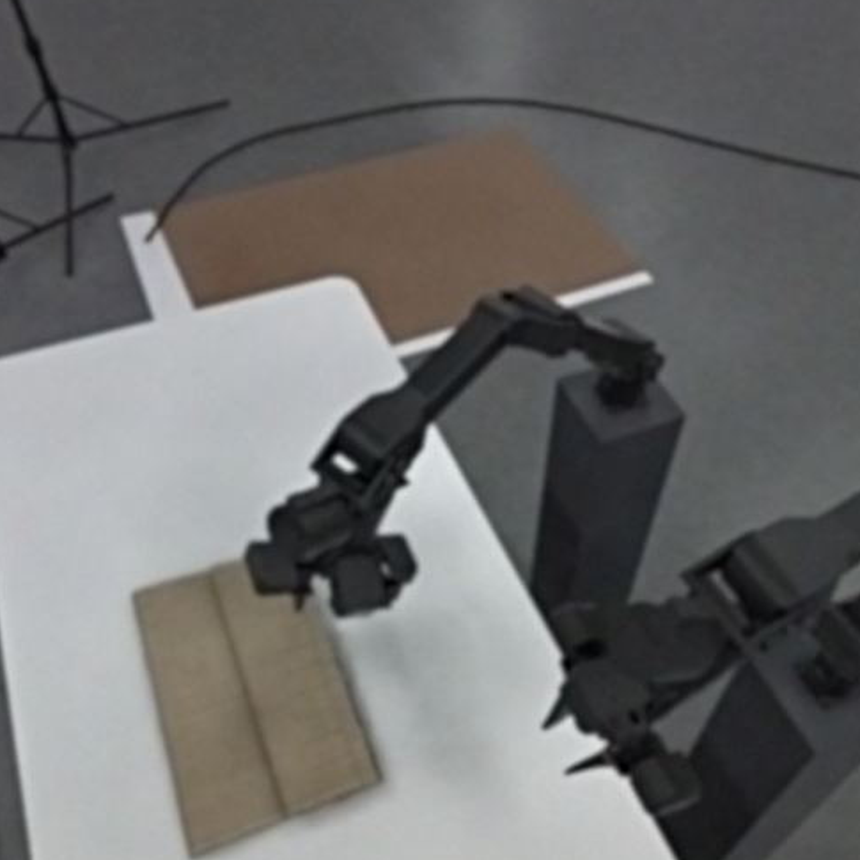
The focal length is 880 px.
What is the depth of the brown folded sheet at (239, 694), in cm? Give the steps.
Physical size ≈ 20.1 cm
Opposite edges: (161, 725), (336, 658)
Size in pixels = sqrt((336 - 161)^2 + (725 - 658)^2) = 187 px
Depth = focal length * physical size / size in pixels = 880 * 20.1 / 187 = 94.6 cm
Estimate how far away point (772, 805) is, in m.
1.106
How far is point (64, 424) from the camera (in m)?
1.227
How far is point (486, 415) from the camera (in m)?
2.342
